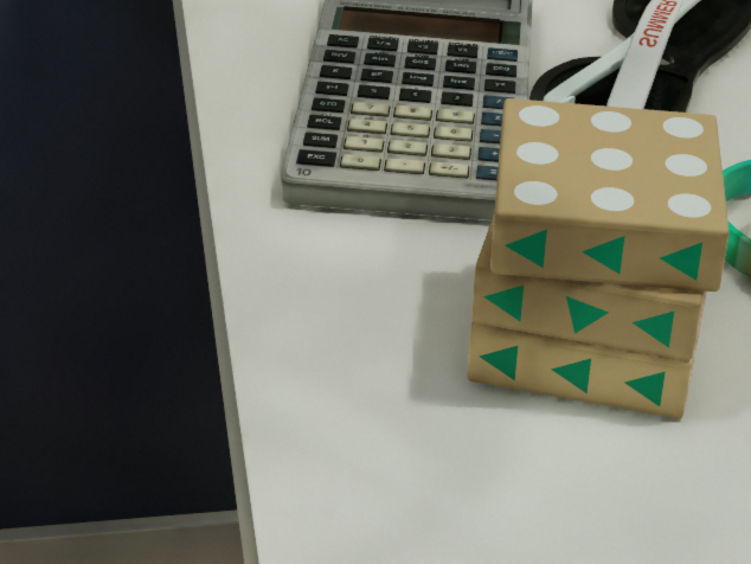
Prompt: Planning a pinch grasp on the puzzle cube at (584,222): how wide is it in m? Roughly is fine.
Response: about 0.06 m

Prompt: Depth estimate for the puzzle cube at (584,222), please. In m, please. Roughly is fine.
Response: about 0.45 m

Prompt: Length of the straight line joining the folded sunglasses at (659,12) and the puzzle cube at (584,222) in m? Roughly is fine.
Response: about 0.17 m

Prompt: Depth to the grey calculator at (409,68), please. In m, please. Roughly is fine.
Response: about 0.60 m

